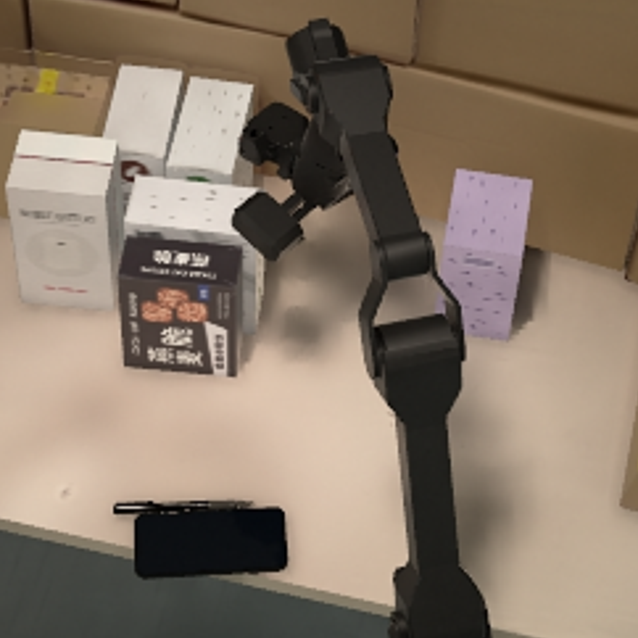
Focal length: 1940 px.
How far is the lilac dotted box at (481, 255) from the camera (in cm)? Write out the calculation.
Actual size ≈ 17.8 cm
Edges: (471, 334), (493, 174)
Apparent size = √((493 - 471)² + (334 - 174)²) = 162 px
Depth = focal length · actual size / apparent size = 1940 · 17.8 / 162 = 213.2 cm
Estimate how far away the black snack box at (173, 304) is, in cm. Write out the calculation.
Actual size ≈ 12.6 cm
Edges: (119, 300), (241, 311)
Apparent size = √((241 - 119)² + (311 - 300)²) = 122 px
Depth = focal length · actual size / apparent size = 1940 · 12.6 / 122 = 200.4 cm
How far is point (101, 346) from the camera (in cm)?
207.8
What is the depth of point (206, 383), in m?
2.056
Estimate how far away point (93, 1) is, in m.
2.094
